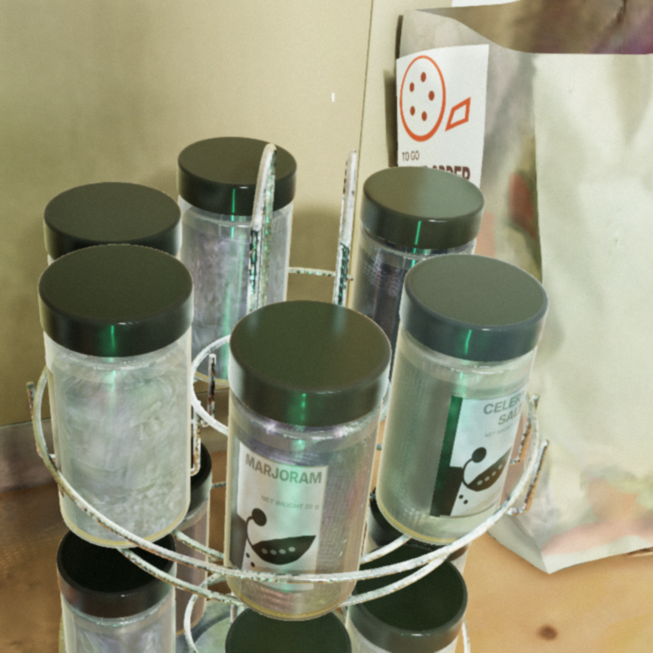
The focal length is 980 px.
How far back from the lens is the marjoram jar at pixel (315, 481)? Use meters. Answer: About 0.270 meters
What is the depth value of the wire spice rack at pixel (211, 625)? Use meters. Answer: About 0.468 meters
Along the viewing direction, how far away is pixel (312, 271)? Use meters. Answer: About 0.425 meters
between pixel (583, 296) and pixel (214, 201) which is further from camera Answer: Pixel (583, 296)
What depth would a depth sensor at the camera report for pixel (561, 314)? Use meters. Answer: About 0.447 meters
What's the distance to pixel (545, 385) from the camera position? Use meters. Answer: About 0.467 meters
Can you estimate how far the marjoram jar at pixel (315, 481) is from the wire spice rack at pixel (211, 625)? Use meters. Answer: About 0.228 meters
